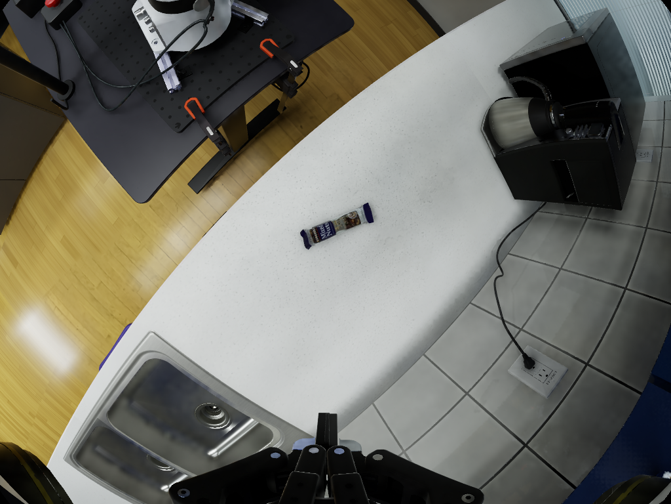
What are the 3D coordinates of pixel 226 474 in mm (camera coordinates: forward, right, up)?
(88, -46, -94)

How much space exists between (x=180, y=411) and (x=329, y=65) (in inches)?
66.99

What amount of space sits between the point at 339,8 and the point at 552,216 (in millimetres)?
837

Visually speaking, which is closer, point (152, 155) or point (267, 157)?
point (152, 155)

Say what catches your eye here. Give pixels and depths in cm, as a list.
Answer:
- steel coffee carafe [508, 124]: 59.3 cm
- snack bar [328, 227]: 58.0 cm
- socket [550, 371]: 42.9 cm

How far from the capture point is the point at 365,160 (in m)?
0.594

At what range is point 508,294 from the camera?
2.189ft

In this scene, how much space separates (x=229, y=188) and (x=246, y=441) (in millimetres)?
1119

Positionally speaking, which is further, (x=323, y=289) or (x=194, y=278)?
(x=323, y=289)

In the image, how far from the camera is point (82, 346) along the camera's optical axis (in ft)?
3.928

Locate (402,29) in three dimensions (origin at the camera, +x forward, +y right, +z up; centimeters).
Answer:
(137.5, 42.5, 140.8)

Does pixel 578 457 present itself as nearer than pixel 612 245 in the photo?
Yes

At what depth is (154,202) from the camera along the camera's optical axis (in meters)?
1.220

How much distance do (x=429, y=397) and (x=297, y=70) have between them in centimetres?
77.7

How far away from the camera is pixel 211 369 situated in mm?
586

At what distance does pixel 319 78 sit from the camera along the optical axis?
1.324 metres

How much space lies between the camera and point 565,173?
508 millimetres

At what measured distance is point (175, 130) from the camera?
0.430 meters
